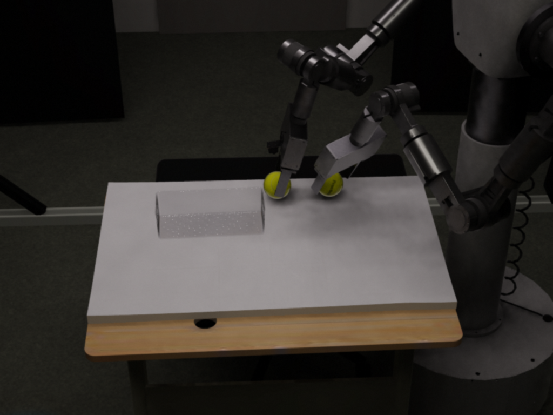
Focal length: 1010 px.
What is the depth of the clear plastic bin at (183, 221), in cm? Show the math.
Actual size ≈ 27.2 cm
Edge pixels: (155, 215), (265, 210)
Apparent size = √((265 - 155)² + (215 - 210)²) = 110 px
Distance = focal length × actual size / apparent size = 1010 × 27.2 / 110 = 249.7 cm
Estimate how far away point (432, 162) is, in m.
2.153
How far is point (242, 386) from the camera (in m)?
2.340
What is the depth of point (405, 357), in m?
2.300
